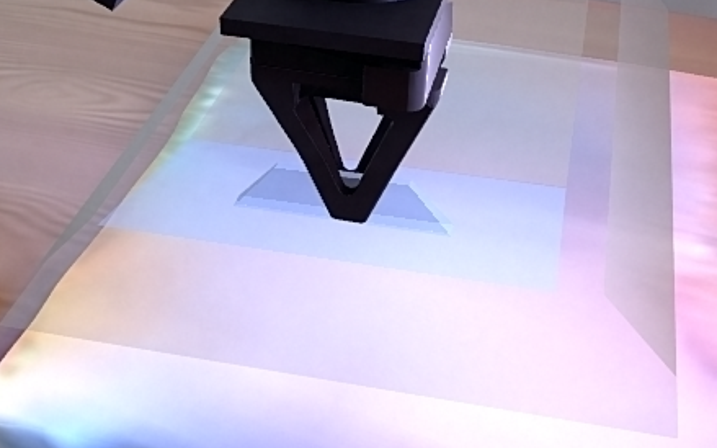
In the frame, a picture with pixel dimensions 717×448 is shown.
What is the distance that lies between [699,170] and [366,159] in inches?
11.68

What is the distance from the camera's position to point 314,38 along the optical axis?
327 millimetres

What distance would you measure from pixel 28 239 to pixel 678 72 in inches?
17.71

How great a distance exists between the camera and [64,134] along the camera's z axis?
2.149ft

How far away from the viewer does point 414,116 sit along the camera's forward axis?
1.200 ft

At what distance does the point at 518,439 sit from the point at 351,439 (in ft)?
0.23

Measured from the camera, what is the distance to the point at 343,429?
44.1 centimetres

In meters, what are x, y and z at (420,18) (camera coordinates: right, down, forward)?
(0.020, -0.064, 0.334)

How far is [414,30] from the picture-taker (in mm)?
327

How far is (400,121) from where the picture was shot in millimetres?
369

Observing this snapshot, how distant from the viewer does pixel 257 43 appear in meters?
0.36

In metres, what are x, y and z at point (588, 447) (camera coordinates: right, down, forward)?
(0.097, 0.094, 0.439)

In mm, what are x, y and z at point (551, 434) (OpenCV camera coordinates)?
(82, 90, 444)

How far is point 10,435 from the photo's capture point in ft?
1.42

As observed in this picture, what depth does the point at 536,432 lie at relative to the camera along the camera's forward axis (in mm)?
445
